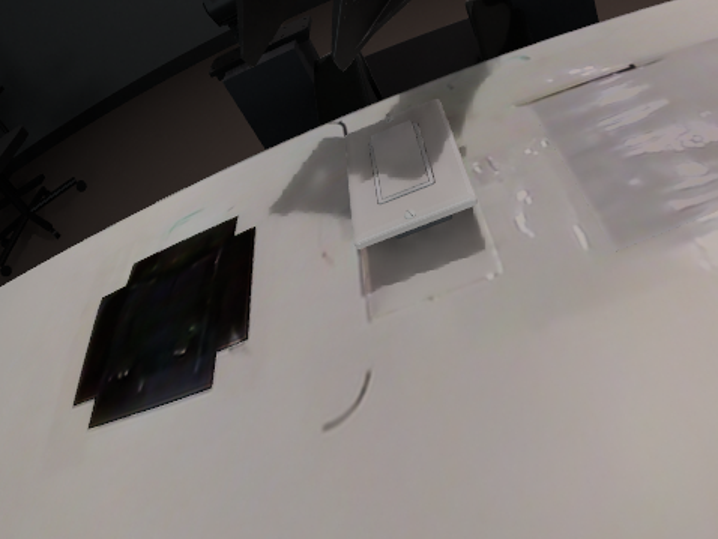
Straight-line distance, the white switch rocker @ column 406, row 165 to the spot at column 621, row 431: 7.2 inches.
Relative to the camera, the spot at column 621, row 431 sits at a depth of 7.9 inches.
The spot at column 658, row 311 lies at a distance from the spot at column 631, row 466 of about 2.8 inches.
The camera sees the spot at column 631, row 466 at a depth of 7.4 inches.
